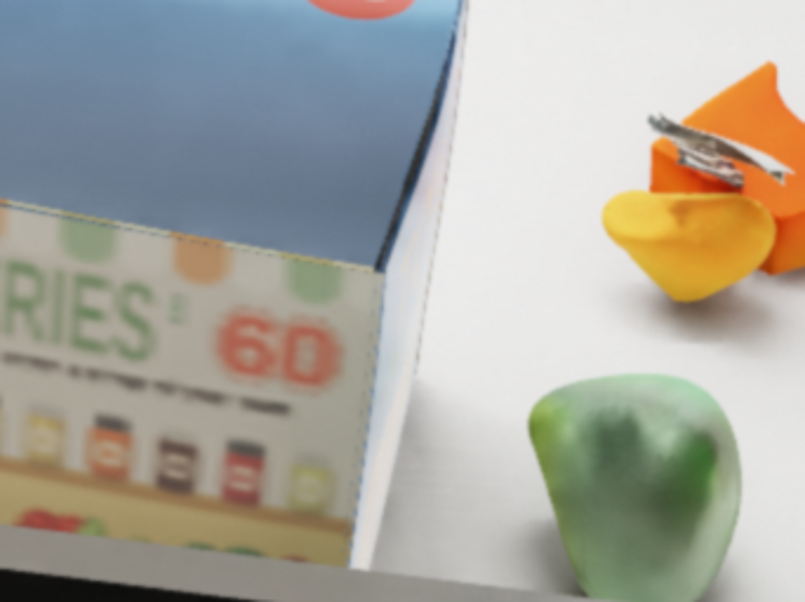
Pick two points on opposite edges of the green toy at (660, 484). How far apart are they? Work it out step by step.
True size ≈ 5.5 cm
Edges: (555, 519), (738, 459)
Size in pixels = √((738 - 555)² + (519 - 459)²) = 193 px
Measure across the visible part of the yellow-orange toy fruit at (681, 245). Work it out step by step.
True size ≈ 5.2 cm
Edges: (614, 244), (771, 248)
Size in pixels = √((771 - 614)² + (248 - 244)²) = 157 px
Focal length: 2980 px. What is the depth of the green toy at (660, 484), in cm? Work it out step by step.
Depth = focal length × true size / size in pixels = 2980 × 5.5 / 193 = 84.9 cm
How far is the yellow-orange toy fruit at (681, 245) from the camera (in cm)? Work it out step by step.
Depth = focal length × true size / size in pixels = 2980 × 5.2 / 157 = 98.7 cm
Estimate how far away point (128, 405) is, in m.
0.759
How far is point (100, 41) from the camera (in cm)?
78.5
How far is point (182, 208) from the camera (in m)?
0.733
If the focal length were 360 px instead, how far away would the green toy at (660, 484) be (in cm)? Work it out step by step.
Depth = focal length × true size / size in pixels = 360 × 5.5 / 193 = 10.3 cm
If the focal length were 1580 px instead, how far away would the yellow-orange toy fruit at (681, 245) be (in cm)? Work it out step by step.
Depth = focal length × true size / size in pixels = 1580 × 5.2 / 157 = 52.3 cm
